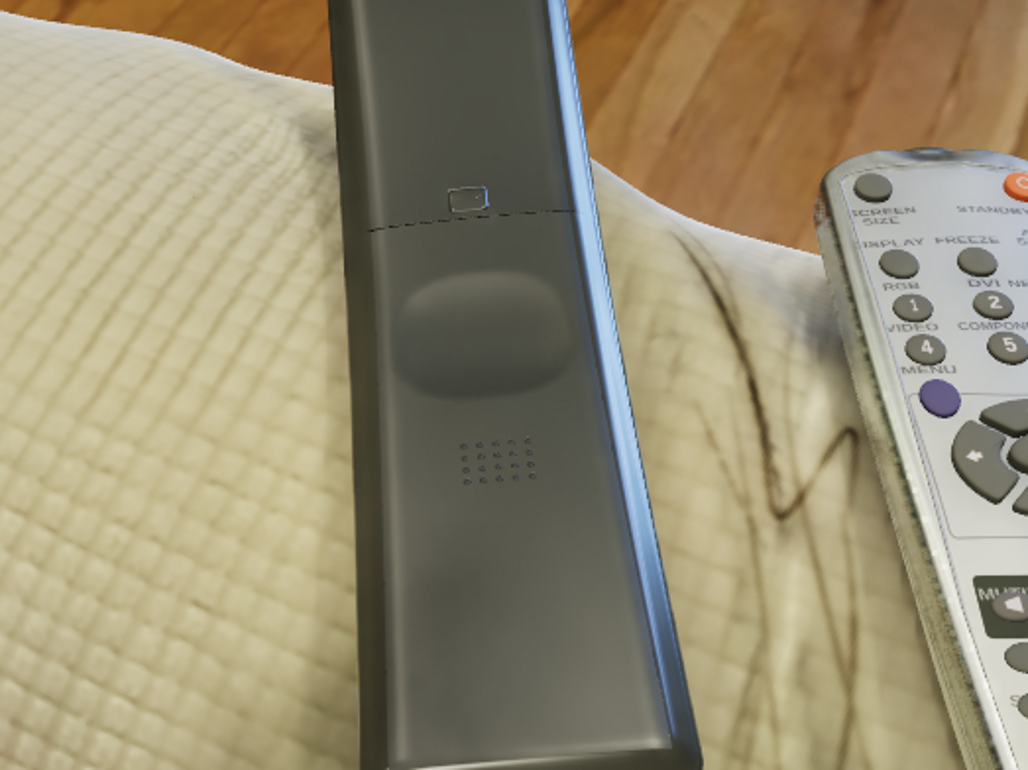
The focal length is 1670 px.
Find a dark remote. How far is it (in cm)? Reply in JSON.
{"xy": [455, 38], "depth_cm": 32.9}
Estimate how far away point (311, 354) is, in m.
0.311
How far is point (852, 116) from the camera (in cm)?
139.0
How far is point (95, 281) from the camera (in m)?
0.324
